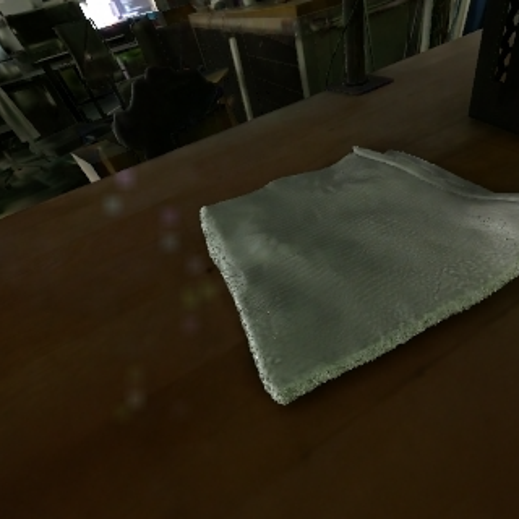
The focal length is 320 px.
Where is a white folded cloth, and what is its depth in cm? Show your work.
Position in the image: (386, 237)
Endpoints: (236, 308), (515, 193)
Size in pixels = √((515 - 236)² + (308 - 193)²) = 302 px
True size ≈ 20.3 cm
Depth = focal length × true size / size in pixels = 320 × 20.3 / 302 = 21.5 cm
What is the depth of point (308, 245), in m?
0.226
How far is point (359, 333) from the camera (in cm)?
17.1
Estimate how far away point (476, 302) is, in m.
0.178
